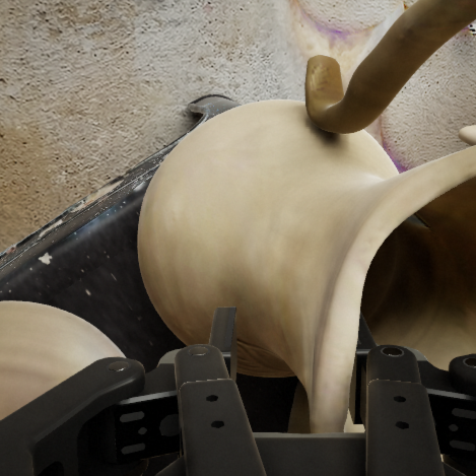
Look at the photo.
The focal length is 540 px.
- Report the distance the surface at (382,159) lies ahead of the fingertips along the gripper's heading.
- approximately 5 in
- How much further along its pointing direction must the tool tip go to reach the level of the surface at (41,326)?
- approximately 3 in
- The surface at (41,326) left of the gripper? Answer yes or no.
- yes
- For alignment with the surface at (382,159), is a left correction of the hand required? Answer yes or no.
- no
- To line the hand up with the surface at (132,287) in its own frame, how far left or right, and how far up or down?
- left 4 in, down 2 in
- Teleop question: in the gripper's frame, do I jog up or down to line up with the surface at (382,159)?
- up
